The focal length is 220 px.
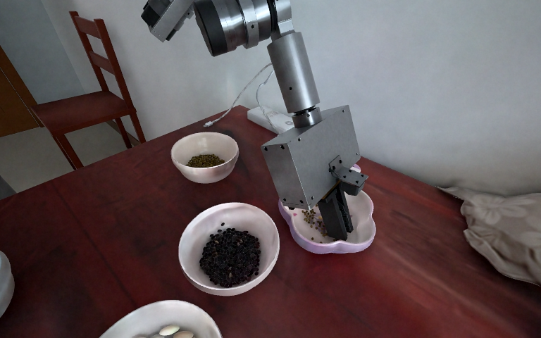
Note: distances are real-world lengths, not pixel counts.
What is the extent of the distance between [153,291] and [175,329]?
0.073 meters

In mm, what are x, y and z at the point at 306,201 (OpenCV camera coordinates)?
(41, 37, 249)

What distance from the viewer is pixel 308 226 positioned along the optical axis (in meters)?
0.359

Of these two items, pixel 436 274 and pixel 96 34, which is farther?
pixel 96 34

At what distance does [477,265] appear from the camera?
32.5cm

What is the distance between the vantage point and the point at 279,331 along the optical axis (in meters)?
0.250

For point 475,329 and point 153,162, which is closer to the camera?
point 475,329

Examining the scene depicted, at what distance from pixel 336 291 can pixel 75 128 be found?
140.7 cm

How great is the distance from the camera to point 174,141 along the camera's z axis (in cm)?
53.2

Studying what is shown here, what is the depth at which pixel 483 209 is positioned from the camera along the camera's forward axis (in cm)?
37.2

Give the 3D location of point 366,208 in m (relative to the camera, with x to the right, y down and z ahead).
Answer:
(0.158, 0.066, 0.368)

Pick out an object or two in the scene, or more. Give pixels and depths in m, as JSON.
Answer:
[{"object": "white bowl", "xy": [199, 258], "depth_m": 0.295}, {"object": "beige floral cloth", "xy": [499, 241], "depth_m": 0.320}]

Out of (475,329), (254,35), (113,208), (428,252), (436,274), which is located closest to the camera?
(254,35)

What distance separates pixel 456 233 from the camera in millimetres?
367

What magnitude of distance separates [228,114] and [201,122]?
89mm

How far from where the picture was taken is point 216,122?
0.615 m

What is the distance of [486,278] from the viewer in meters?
0.310

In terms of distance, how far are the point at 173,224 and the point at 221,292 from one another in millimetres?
166
